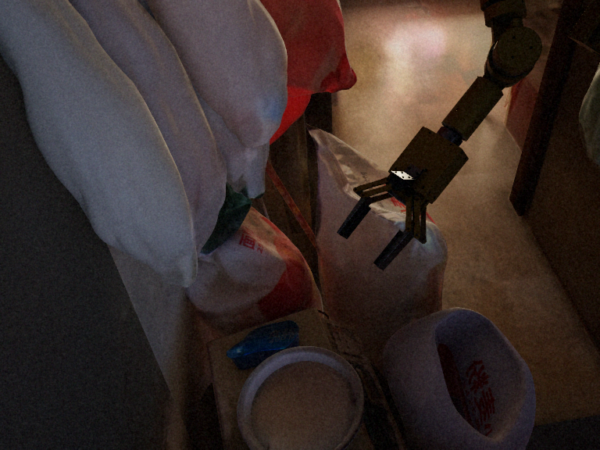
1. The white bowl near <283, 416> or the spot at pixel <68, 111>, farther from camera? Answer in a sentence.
The white bowl near <283, 416> is more distant.
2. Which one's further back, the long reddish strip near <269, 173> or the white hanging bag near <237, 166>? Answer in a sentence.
That's the long reddish strip.
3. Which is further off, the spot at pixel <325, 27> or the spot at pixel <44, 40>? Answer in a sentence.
I'd go with the spot at pixel <325, 27>.
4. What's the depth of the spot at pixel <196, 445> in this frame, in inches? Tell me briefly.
Close to 39.7 in.
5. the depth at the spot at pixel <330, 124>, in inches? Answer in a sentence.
It's about 68.7 in away.
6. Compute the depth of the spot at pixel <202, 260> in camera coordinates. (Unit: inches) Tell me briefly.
Somewhere near 43.7 in.
